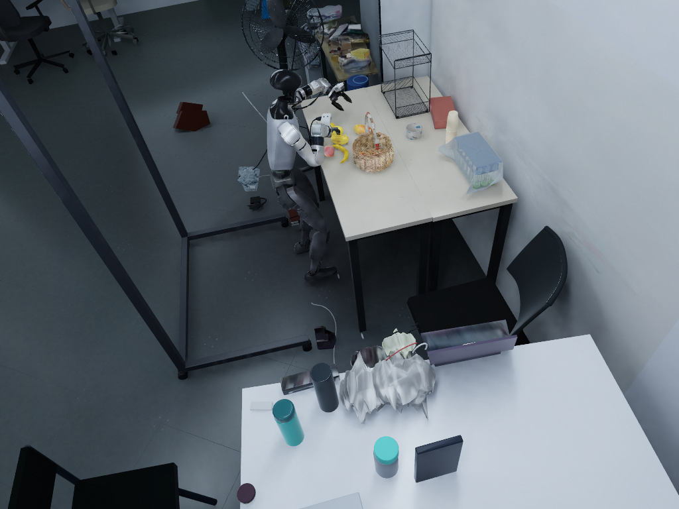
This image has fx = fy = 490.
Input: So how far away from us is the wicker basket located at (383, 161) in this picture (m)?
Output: approx. 2.39 m
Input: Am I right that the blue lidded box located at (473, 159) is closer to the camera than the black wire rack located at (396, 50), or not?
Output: yes
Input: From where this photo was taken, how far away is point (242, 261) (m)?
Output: approx. 3.18 m
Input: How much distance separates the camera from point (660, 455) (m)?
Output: approx. 1.70 m
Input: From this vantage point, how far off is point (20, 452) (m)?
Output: approx. 1.57 m
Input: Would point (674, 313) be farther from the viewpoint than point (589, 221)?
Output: no
